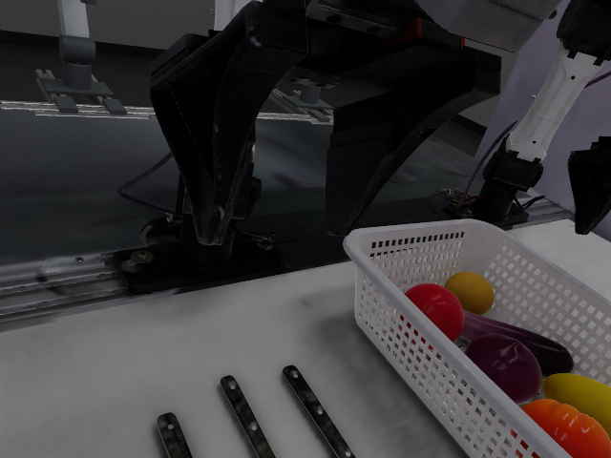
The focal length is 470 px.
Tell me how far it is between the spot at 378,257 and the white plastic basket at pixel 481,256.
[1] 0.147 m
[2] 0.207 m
1
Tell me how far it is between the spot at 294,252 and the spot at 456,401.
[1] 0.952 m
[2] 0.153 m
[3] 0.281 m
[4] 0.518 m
3
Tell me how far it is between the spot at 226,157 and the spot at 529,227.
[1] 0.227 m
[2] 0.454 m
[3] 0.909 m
3
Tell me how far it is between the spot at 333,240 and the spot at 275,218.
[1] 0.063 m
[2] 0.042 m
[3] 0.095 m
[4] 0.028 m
3
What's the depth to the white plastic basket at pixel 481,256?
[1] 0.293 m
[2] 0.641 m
2
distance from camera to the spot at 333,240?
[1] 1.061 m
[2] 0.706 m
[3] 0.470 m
2
